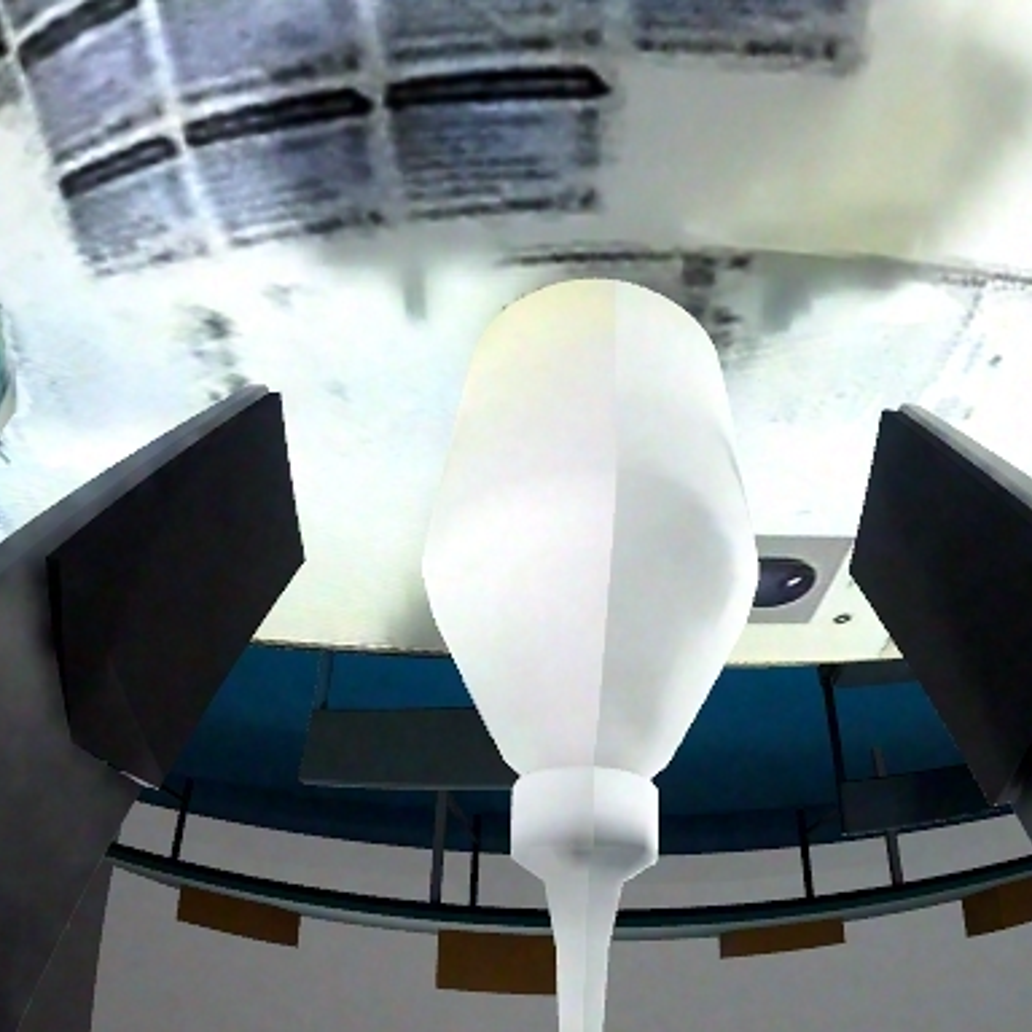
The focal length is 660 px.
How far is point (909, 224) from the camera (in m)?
0.154
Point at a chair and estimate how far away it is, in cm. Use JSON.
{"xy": [380, 743], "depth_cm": 67.9}
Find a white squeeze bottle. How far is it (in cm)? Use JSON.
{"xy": [616, 495], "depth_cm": 11.6}
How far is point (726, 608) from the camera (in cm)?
12.5
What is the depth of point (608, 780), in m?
0.105
